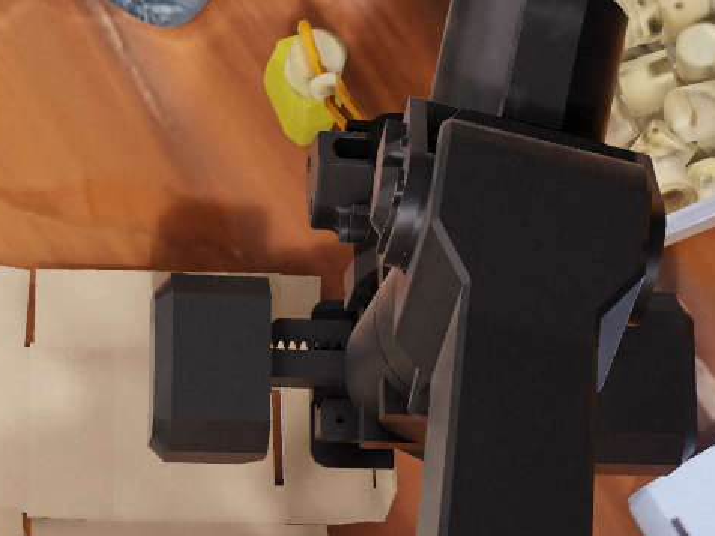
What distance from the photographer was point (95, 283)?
1.09m

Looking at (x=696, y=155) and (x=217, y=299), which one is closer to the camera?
(x=217, y=299)

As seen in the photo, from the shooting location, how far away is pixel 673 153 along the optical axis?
3.605 feet

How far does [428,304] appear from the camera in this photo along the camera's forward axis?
794 mm

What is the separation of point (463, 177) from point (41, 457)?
0.31 meters

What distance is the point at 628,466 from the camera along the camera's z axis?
989 mm

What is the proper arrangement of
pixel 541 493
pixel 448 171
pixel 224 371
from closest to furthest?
1. pixel 541 493
2. pixel 448 171
3. pixel 224 371

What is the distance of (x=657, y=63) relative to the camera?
110.7 centimetres

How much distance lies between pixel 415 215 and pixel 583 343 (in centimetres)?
7.0

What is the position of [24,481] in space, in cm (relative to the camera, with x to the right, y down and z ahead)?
(-12.1, 7.8, 105.3)

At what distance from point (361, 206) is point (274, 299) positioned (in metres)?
0.14

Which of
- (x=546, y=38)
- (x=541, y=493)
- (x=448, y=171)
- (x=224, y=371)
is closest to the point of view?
(x=541, y=493)

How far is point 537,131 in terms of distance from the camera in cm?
86.4

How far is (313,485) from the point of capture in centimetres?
107.1

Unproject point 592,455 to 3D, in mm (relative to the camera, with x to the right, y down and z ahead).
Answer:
(60, 48, 735)

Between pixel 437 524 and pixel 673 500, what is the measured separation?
0.38m

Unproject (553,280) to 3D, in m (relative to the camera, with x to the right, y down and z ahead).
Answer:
(0.053, 0.003, 0.782)

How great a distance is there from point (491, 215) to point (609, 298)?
40 mm

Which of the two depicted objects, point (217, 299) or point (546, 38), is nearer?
point (546, 38)

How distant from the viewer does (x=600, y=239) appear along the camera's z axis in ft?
2.61

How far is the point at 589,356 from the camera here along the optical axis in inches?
30.14

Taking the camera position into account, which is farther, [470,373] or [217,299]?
[217,299]
